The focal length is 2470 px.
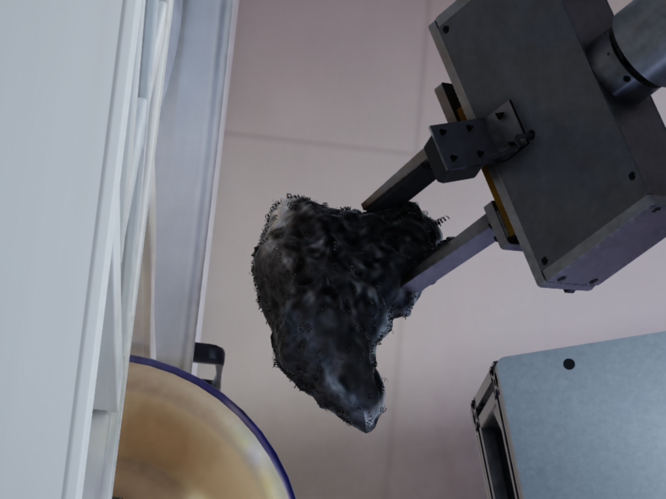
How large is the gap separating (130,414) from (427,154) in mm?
276

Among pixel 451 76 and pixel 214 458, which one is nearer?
pixel 451 76

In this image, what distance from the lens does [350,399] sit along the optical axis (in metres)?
1.329

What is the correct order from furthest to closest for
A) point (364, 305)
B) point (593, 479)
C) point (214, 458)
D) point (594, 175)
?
point (593, 479) > point (214, 458) > point (364, 305) > point (594, 175)

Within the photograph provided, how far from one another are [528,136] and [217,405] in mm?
256

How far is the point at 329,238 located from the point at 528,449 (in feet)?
2.375

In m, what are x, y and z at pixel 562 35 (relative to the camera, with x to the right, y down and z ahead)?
(0.118, -0.110, 1.269)

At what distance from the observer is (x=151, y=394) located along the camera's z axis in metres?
1.419

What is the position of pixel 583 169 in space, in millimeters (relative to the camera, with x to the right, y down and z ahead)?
(127, -40, 1255)

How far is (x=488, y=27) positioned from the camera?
4.281ft

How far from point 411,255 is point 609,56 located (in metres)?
0.176

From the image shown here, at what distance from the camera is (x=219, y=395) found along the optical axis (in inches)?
55.33

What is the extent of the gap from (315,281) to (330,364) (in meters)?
0.046

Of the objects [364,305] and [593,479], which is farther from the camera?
[593,479]

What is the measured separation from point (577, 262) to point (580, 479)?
2.590ft

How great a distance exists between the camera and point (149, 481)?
1.504 m

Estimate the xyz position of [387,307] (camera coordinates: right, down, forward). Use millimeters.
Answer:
(30, 32, 1356)

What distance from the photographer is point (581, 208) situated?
1254 millimetres

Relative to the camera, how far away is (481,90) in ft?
4.283

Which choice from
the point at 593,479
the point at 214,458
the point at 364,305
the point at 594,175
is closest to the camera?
the point at 594,175

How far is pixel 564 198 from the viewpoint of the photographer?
1262 millimetres

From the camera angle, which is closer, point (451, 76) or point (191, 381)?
point (451, 76)

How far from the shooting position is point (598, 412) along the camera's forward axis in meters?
2.040
